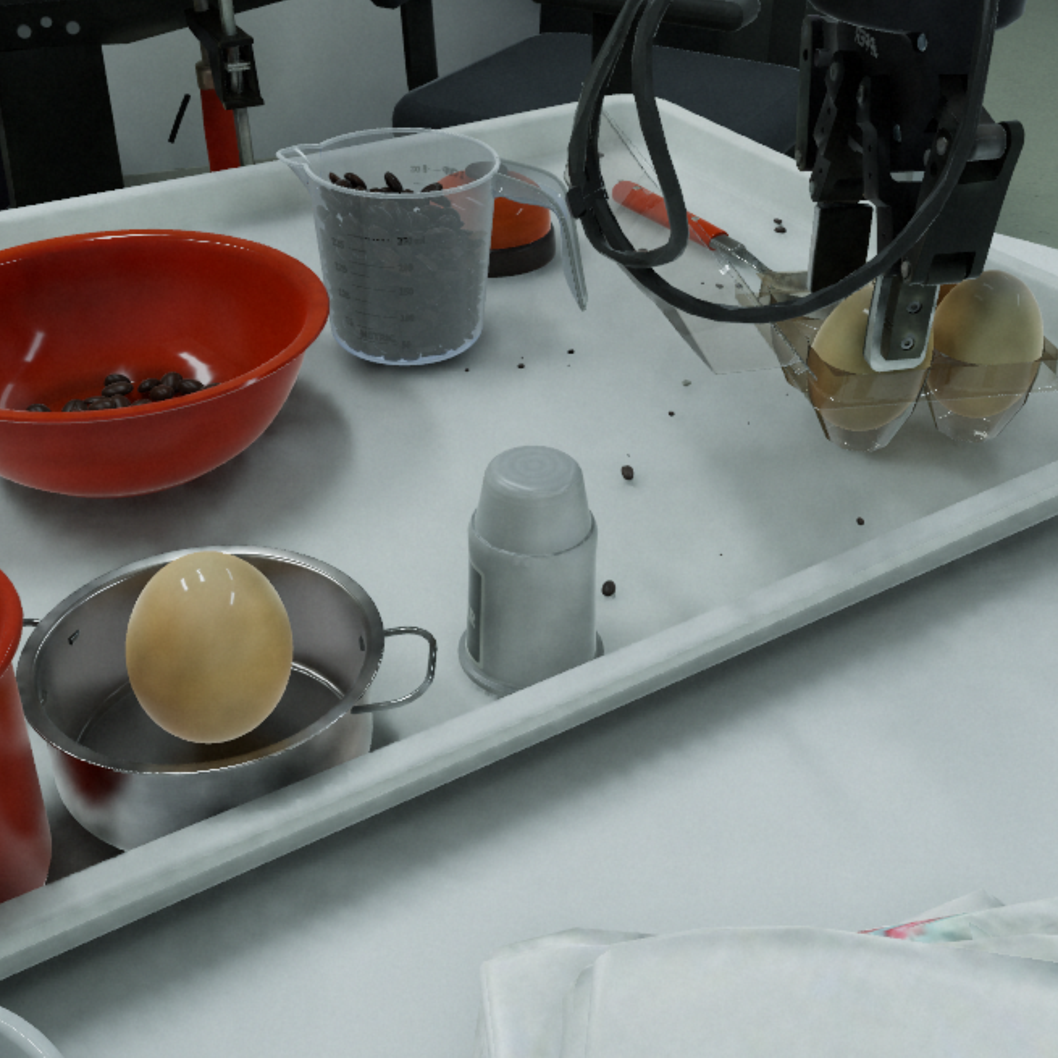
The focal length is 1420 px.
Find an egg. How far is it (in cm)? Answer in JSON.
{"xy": [193, 643], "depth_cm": 36.8}
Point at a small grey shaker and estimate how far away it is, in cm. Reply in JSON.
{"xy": [512, 625], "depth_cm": 42.2}
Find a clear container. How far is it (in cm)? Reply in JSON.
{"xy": [396, 257], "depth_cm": 58.0}
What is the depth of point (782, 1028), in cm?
24.8
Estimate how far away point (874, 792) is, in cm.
41.1
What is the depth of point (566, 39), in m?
2.028
